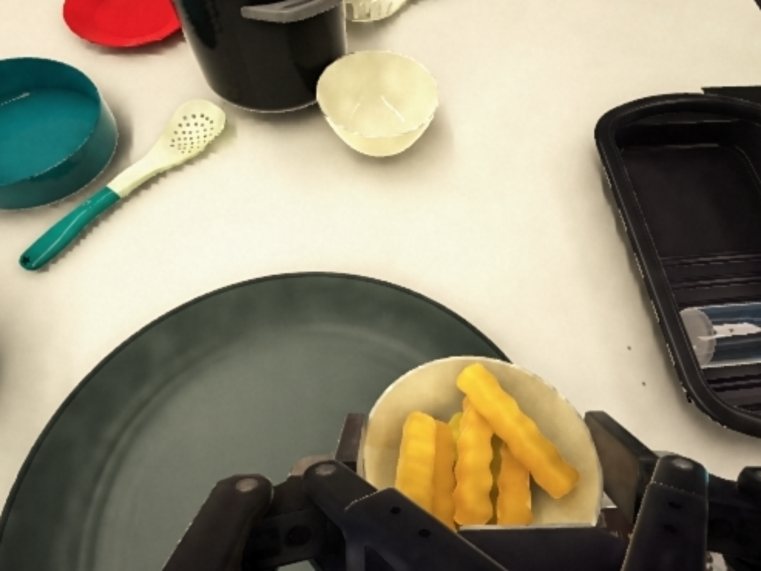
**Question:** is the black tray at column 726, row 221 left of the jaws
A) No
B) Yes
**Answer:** A)

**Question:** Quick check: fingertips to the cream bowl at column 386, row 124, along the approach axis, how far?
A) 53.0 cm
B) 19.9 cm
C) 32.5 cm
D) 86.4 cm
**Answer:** B)

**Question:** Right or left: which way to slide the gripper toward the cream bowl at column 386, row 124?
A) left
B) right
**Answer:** A)

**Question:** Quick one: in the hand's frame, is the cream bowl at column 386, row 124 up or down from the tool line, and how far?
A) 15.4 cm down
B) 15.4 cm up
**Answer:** B)

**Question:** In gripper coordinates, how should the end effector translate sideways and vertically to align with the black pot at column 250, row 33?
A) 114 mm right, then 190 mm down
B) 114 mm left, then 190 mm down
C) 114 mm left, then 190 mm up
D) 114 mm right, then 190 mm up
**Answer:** C)

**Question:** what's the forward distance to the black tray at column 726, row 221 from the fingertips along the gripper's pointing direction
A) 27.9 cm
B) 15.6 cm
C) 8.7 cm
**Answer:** B)

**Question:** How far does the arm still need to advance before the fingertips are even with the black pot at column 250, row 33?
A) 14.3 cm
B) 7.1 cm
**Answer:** A)

